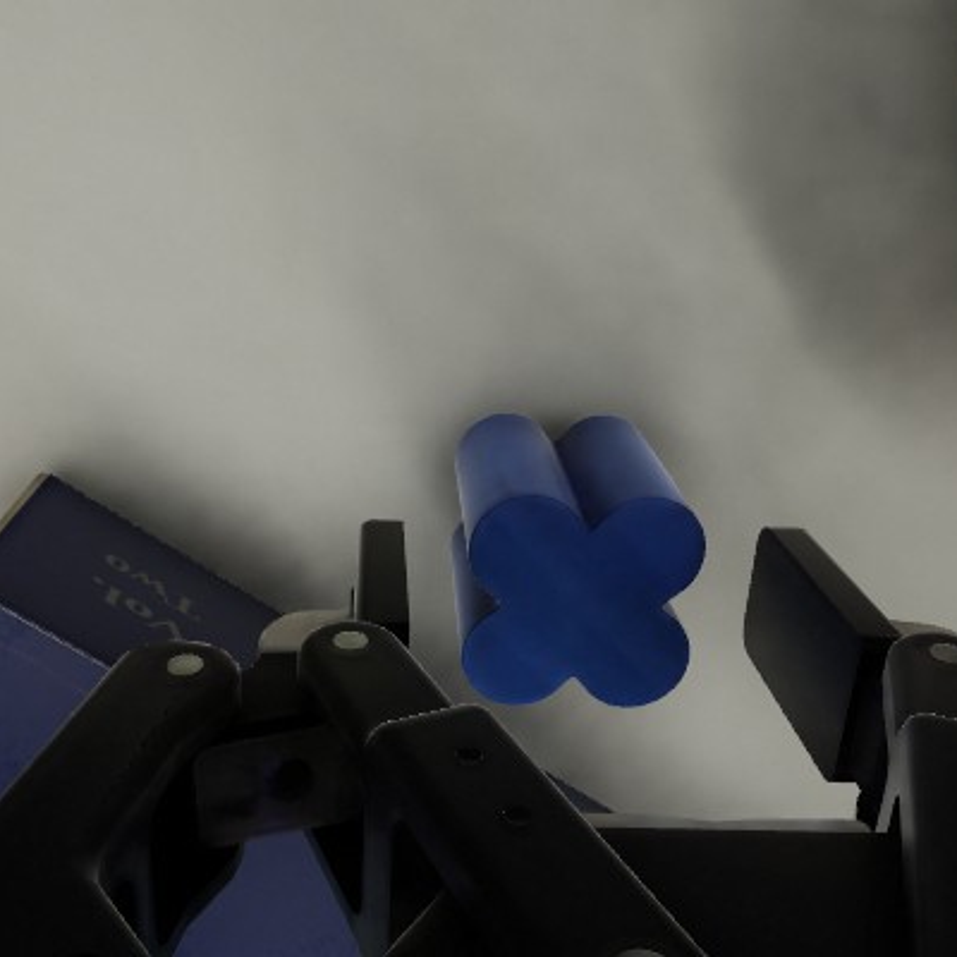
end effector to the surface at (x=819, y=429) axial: 29 millimetres
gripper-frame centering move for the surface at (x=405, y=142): left by 27 millimetres, up by 64 millimetres
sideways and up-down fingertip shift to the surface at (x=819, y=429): right by 49 millimetres, up by 14 millimetres
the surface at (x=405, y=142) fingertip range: 76 millimetres
